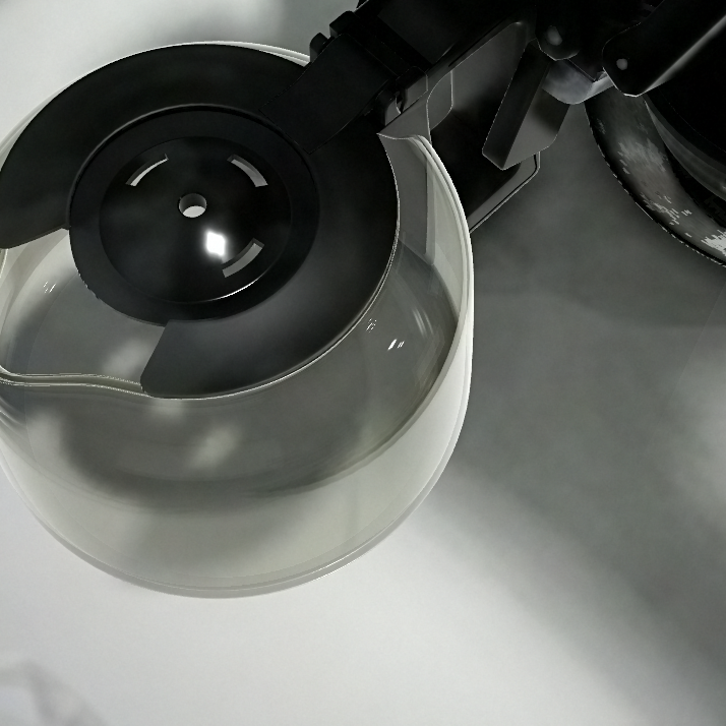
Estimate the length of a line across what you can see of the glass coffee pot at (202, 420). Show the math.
Real span ≈ 12.9 cm
Edges: (197, 41), (380, 542)
Span in the image = sqrt((380 - 197)^2 + (542 - 41)^2) = 533 px
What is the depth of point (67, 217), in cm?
50.0
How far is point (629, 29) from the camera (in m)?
0.49
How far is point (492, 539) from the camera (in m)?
0.57
